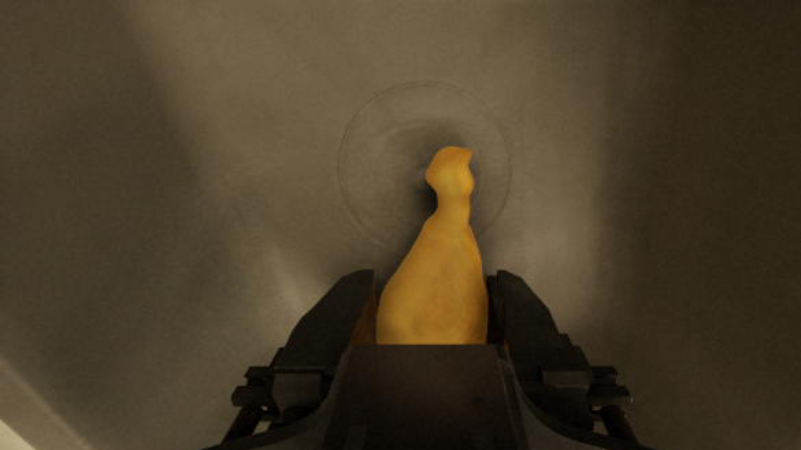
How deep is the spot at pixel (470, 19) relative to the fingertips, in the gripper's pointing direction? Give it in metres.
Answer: Still 0.010 metres.
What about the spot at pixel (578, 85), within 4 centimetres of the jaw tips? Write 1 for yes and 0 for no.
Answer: 0
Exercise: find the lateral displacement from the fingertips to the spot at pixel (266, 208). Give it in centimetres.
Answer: 6.0 centimetres to the left.
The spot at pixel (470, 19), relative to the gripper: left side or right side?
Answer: Should be right.
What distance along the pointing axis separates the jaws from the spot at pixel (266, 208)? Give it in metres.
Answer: Something like 0.008 metres.
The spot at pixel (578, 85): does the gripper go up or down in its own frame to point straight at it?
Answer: Move up.
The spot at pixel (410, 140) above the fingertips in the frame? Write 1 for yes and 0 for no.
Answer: 1.
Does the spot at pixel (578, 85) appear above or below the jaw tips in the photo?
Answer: The spot at pixel (578, 85) appears above the jaw tips in the photo.
